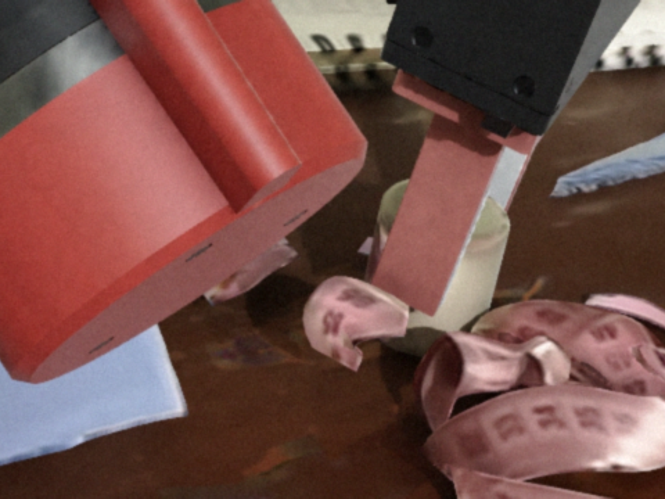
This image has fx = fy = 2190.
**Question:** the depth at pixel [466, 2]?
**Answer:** 503 millimetres

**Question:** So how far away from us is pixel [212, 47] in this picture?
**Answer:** 286 millimetres

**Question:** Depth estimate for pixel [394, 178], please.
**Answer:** 701 millimetres

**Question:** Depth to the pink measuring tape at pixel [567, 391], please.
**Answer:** 562 millimetres

